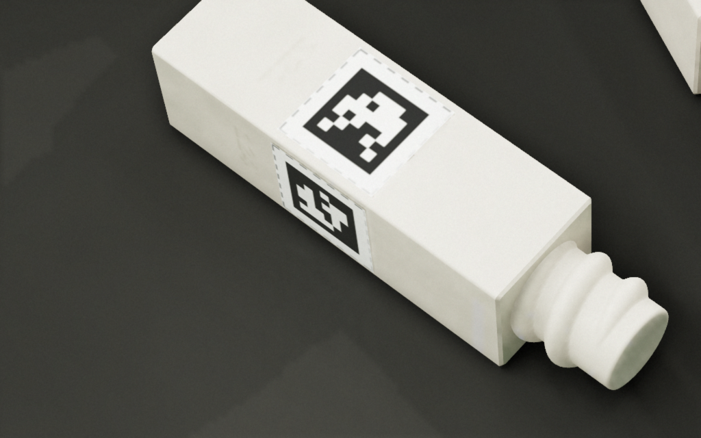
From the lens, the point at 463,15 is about 0.62 metres away.
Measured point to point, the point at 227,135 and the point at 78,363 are 0.06 metres apart.
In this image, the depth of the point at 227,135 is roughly 0.59 metres.
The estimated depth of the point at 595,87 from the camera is 0.61 metres.
